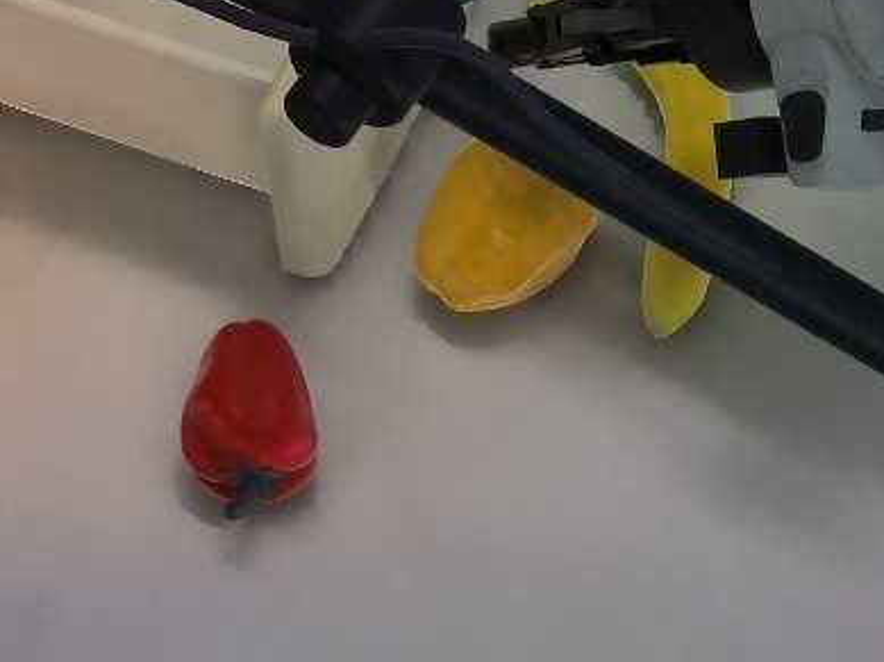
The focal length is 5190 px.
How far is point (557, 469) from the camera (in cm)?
246.6
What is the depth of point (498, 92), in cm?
157.8
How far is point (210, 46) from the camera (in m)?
2.555
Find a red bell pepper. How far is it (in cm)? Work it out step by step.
Pixel: (267, 401)
Edge pixels: (209, 344), (285, 497)
Apparent span = sqrt((285 - 209)^2 + (497 - 344)^2) = 171 px
True span: about 8.1 cm
Depth = focal length * true span / apparent span = 5190 * 8.1 / 171 = 245.8 cm
